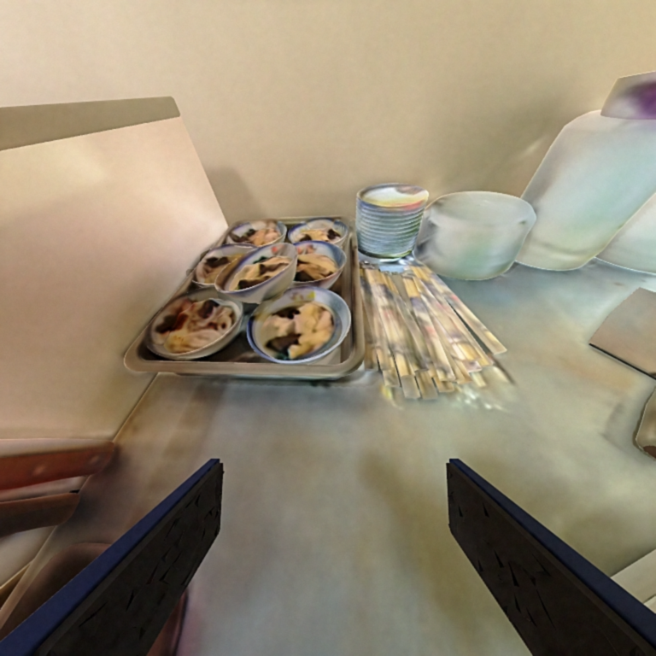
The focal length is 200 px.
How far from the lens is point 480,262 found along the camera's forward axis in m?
0.34

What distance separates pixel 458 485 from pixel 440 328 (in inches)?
10.13

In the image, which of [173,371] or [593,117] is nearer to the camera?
[173,371]

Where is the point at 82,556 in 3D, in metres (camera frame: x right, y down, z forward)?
(-0.205, 0.191, 0.166)

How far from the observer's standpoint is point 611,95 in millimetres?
260

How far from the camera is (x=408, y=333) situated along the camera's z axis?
0.895 feet

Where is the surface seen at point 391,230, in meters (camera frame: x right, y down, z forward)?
(0.112, -0.173, 0.352)

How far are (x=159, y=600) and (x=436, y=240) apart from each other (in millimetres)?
448

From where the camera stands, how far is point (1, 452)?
0.14 metres

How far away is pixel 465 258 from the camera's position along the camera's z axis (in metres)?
0.34

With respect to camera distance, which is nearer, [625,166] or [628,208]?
[625,166]

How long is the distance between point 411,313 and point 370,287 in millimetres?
84

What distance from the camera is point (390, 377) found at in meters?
0.25

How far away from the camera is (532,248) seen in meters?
0.36

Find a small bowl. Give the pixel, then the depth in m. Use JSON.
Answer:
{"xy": [269, 264], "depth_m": 0.296}

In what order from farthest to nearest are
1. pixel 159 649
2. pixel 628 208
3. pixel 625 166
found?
pixel 628 208
pixel 625 166
pixel 159 649

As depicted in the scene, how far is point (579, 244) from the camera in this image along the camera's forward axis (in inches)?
13.09

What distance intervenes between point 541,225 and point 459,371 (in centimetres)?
33.0
